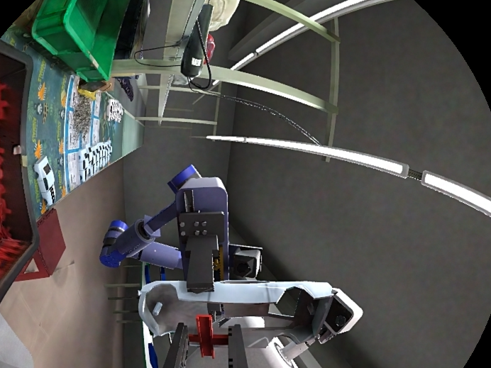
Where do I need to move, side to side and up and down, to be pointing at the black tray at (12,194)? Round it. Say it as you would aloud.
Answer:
Thirty-three centimetres to the left, eight centimetres up
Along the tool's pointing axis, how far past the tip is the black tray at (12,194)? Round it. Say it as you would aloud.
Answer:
Ten centimetres
